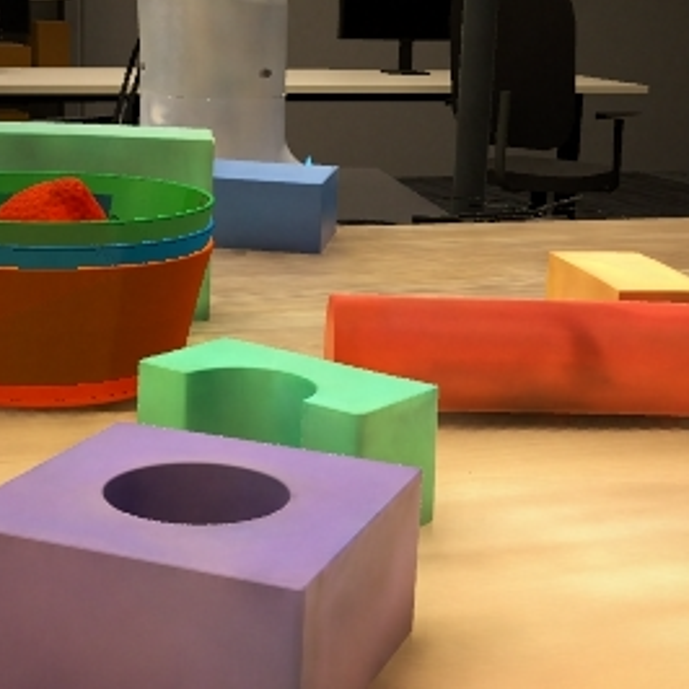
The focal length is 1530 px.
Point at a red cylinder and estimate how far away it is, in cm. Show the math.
Pixel: (496, 338)
Edge pixels: (552, 411), (555, 300)
Size in the image = √((555 - 552)² + (411 - 300)²) = 111 px
True size ≈ 3.7 cm
Depth = focal length × true size / size in the image = 1530 × 3.7 / 111 = 51.0 cm
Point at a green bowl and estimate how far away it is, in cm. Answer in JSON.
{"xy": [151, 213], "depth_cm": 57.0}
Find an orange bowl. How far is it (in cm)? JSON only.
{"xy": [130, 312], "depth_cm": 49.1}
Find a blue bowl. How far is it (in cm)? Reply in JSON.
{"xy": [34, 260], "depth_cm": 47.1}
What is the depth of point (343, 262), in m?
0.776
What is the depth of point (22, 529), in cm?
28.9
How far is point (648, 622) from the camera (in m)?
0.353
